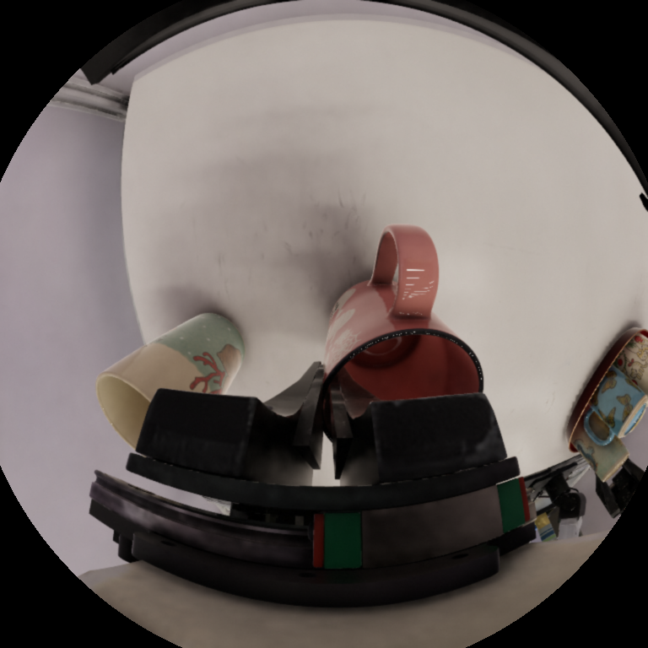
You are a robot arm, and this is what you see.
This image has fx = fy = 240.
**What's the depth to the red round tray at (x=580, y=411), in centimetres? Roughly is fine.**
23

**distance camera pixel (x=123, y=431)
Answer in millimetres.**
143

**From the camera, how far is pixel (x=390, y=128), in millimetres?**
161

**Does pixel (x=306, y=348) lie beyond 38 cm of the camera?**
No

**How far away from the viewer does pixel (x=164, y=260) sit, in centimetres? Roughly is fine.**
22

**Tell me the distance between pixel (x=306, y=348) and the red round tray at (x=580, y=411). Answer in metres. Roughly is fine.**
0.48

